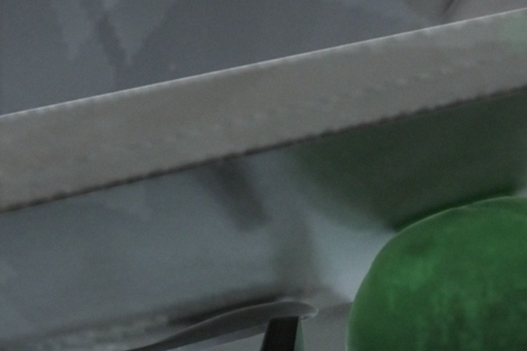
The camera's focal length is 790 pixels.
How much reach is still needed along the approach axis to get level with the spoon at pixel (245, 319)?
3.9 centimetres
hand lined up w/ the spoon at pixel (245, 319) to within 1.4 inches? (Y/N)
N
